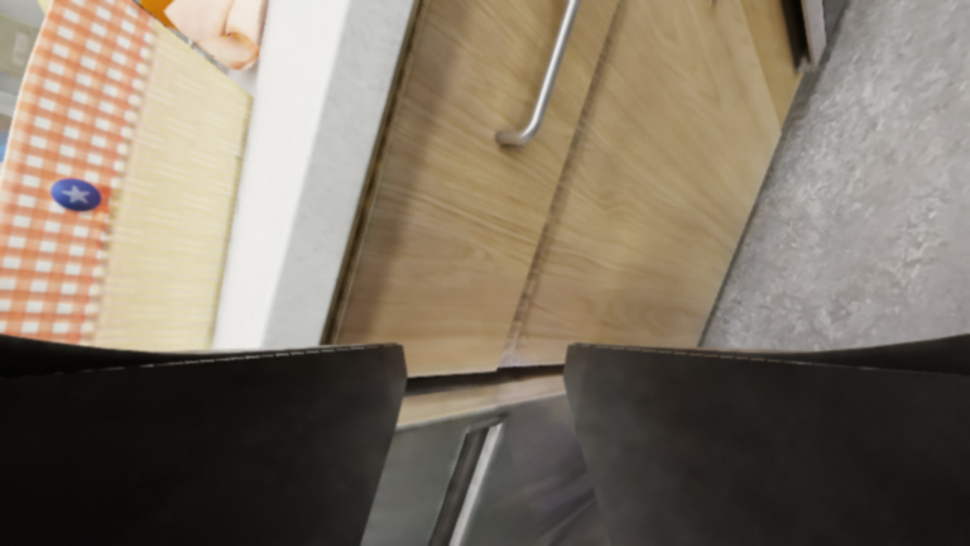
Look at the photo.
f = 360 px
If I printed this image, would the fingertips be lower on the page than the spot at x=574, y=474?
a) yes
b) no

b

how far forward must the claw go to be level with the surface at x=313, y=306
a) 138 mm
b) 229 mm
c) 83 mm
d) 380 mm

c

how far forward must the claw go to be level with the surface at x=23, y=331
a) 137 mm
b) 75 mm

b

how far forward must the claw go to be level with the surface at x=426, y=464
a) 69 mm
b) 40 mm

a

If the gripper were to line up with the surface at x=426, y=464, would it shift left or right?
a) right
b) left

b

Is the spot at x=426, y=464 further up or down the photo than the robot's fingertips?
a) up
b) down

b

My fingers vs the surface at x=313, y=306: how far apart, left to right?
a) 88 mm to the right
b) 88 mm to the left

b

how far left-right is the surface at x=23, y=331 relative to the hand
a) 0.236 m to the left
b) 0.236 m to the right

a

